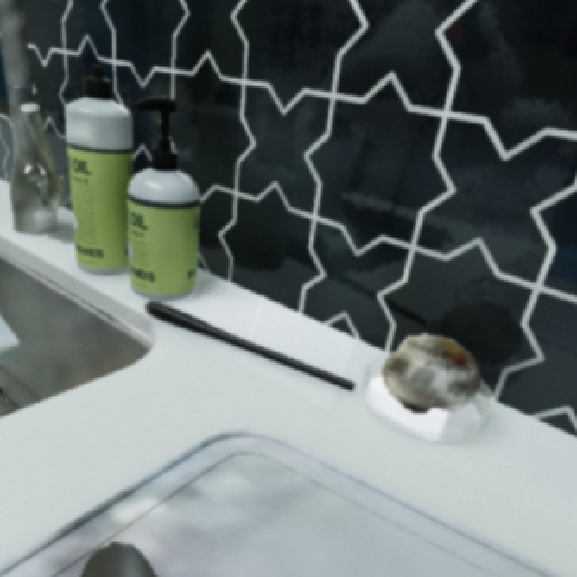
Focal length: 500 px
**Question:** How far does the green soap bottle @ 158,270 lie from the point of view of this shot, in centimeters? Return JSON.
**Answer:** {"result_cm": 51.6}

**Question:** How far does the faucet @ 28,199 lie from the point of view of this shot, in centimeters? Return JSON.
**Answer:** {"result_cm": 62.8}

**Question:** How far does pixel 349,120 lie from the point of view of this shot, in centimeters? Return JSON.
**Answer:** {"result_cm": 46.5}

